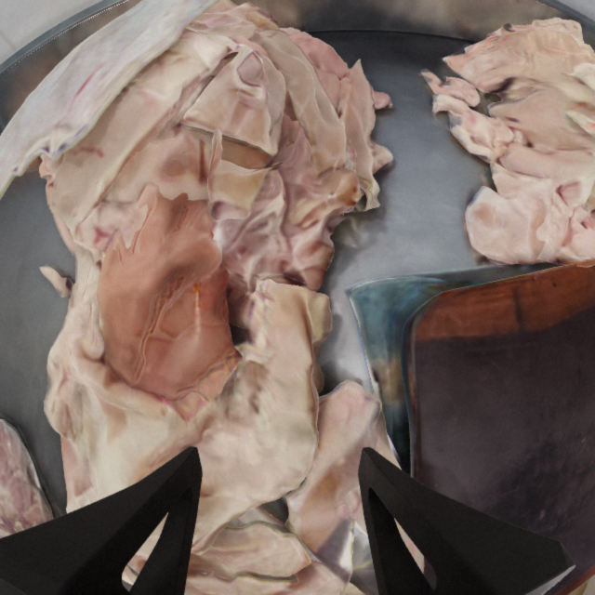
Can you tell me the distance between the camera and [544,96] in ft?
0.61

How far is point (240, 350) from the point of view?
206 millimetres

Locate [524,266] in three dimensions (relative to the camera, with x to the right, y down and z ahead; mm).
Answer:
(204, -28, 224)

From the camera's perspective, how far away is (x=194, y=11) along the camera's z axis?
0.381 feet

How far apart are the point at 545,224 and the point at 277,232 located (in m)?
0.23

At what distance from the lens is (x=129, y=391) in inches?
7.13

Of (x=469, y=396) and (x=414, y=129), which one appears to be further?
(x=414, y=129)

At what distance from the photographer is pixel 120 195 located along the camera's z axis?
0.16 metres

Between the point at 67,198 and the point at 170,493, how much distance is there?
19.9cm

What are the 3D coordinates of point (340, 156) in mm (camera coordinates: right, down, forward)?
(30, -99, 200)

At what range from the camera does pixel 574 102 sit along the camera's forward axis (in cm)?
15.9

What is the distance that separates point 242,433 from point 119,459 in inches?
3.69

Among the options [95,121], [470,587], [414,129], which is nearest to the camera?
[470,587]

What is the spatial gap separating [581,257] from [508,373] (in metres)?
0.14

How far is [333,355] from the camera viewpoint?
21.9 cm

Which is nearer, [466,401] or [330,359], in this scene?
[466,401]

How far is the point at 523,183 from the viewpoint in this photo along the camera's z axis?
0.20 m
